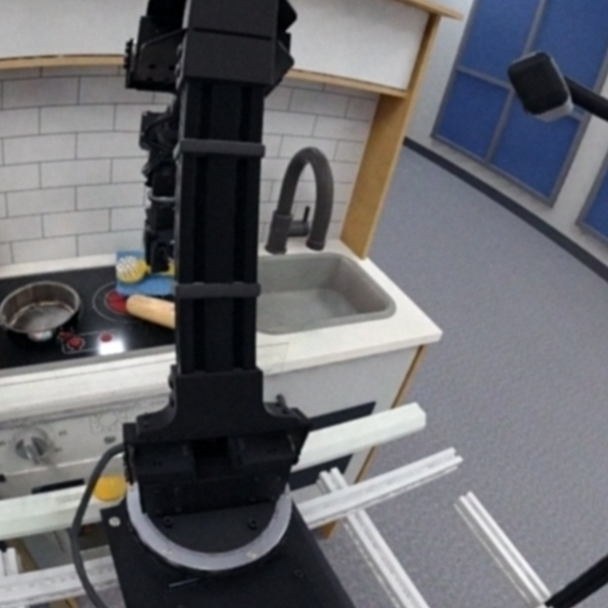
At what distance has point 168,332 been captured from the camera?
1.747 ft

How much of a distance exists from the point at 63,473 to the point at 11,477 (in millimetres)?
66

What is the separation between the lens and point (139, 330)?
524 millimetres

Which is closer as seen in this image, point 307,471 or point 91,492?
point 91,492

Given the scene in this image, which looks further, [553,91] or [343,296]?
[343,296]

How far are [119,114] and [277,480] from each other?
0.497 m

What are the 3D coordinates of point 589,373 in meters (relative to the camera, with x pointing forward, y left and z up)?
(1.858, -1.311, -0.304)

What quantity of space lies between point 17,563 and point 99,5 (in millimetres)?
539

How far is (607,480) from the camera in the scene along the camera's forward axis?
1315 mm

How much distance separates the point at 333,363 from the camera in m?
0.599

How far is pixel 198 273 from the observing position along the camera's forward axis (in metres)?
0.228

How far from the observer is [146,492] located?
0.242 metres

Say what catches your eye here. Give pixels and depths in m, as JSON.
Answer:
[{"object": "bread", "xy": [162, 313], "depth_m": 0.519}, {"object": "silver pot", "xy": [45, 315], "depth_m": 0.505}]

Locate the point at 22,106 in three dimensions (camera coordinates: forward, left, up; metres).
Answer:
(0.472, 0.347, 0.247)

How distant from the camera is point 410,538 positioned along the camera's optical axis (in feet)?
3.437

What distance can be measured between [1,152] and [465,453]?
1379 mm

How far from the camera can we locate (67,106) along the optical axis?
50.2 cm

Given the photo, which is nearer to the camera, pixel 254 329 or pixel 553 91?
pixel 553 91
